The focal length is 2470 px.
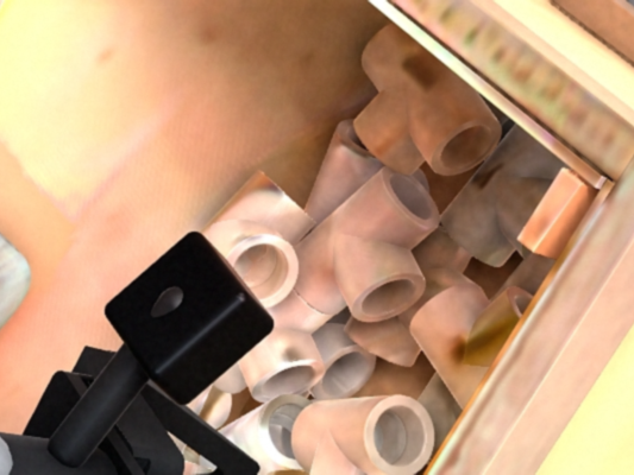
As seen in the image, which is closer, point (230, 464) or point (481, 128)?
point (230, 464)

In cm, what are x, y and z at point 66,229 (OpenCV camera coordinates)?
(-10.2, -0.3, 100.4)

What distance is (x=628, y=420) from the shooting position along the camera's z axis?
79.8cm

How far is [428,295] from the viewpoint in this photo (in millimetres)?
1031

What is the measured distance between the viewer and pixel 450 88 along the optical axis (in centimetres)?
101.0

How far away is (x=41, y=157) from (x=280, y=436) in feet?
0.621

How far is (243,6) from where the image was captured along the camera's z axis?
99.4cm

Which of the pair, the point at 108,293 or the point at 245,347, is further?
the point at 108,293

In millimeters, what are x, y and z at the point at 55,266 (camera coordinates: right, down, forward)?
(-107, 12, 1012)

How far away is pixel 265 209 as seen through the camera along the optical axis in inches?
40.51

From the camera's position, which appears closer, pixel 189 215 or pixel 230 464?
pixel 230 464

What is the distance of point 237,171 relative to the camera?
104.4cm

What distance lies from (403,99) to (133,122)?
11.2cm

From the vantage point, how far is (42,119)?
37.94 inches

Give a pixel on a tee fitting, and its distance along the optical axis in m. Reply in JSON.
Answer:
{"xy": [385, 274], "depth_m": 1.009}

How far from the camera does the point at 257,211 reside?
1029 mm

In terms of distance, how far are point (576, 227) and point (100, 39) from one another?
279 millimetres

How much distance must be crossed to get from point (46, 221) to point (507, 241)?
0.190 m
